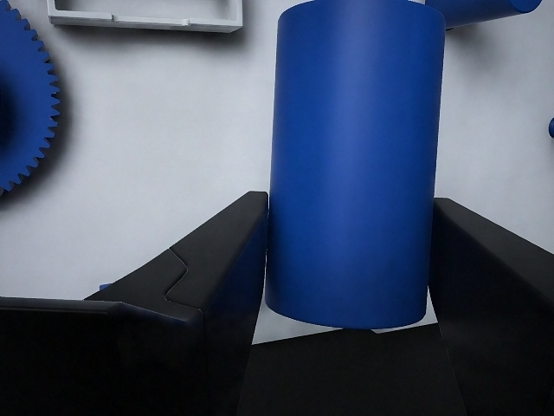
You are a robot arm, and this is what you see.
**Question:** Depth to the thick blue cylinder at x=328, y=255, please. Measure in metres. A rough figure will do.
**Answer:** 0.09 metres

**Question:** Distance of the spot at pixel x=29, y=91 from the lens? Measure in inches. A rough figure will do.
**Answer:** 6 inches

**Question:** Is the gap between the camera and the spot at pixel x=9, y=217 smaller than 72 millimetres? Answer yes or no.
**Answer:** No

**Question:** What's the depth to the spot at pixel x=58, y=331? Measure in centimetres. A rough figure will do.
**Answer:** 4 centimetres

